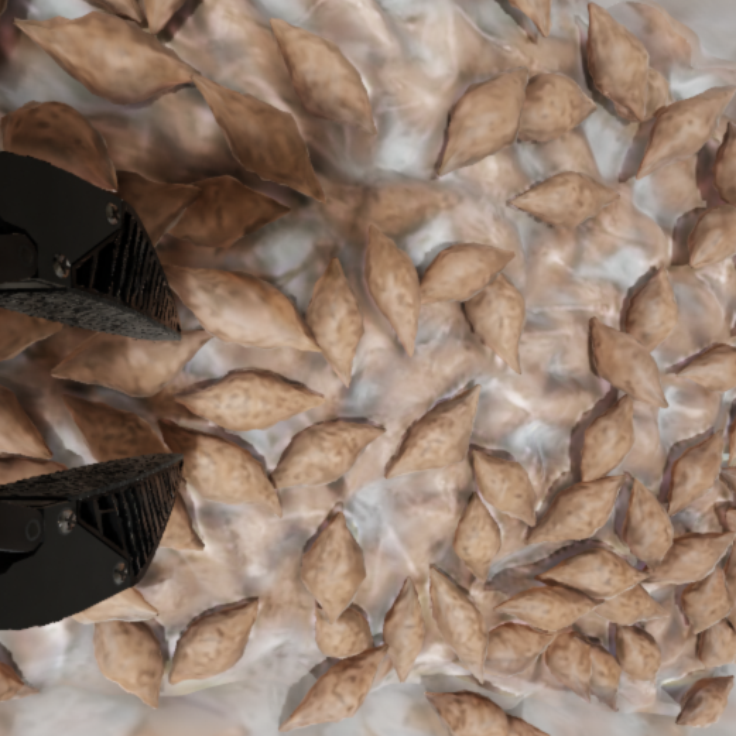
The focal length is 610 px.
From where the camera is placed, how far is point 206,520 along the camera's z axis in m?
0.253

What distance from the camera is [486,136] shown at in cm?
24.0

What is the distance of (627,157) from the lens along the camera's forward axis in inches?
11.59

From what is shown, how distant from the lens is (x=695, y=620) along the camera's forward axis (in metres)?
0.331

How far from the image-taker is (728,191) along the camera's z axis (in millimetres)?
278

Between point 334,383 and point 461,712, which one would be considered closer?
point 334,383

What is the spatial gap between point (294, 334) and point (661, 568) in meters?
0.233

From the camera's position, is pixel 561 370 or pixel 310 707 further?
pixel 561 370

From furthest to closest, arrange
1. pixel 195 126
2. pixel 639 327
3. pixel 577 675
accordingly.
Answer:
1. pixel 577 675
2. pixel 639 327
3. pixel 195 126

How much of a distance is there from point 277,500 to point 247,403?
0.147 feet

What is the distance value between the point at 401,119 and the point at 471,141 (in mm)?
32

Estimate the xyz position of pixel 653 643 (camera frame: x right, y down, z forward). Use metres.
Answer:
(0.157, 0.152, 0.317)

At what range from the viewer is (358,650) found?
0.880ft

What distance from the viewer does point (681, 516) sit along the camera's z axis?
342mm

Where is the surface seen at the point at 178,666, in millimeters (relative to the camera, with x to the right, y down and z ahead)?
(-78, 123, 246)

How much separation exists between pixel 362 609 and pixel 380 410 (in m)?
0.096

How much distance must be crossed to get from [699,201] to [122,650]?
0.326 m

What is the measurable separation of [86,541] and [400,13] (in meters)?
0.222

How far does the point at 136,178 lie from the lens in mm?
207

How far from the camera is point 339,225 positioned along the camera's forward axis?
0.819 feet

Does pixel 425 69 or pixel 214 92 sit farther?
pixel 425 69

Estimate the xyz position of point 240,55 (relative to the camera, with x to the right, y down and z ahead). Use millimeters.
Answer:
(-44, -107, 225)

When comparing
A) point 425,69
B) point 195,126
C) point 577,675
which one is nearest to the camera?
point 195,126
